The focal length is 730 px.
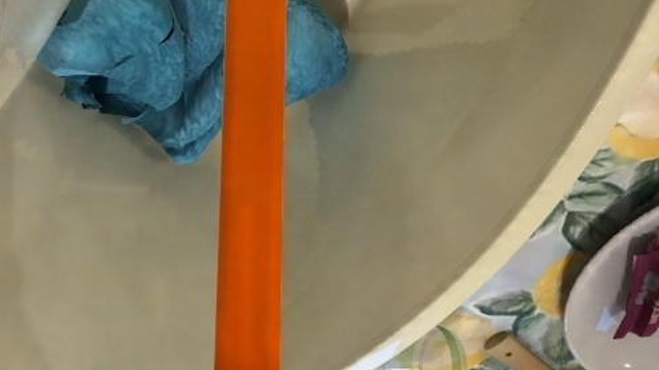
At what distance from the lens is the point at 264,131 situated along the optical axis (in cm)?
12.6

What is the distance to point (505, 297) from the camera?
0.568 metres

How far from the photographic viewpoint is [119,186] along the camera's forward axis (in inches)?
14.13

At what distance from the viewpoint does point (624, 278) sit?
55.9 cm

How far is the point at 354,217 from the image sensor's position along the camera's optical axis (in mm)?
327

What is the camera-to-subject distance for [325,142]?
0.376 m

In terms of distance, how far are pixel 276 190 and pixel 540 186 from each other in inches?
5.26

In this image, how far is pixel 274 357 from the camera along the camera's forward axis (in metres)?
0.118

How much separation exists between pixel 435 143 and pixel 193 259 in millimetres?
135

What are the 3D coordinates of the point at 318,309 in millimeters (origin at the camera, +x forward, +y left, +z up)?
(314, 5, -54)

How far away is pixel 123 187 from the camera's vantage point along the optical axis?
360 millimetres

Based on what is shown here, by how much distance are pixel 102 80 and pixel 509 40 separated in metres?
0.202

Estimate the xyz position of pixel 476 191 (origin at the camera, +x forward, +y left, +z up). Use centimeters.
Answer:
(26.5, -5.1, -0.3)

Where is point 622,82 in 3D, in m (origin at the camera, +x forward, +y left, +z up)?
(0.216, -0.082, 0.029)

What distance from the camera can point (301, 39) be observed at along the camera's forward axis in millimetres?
349
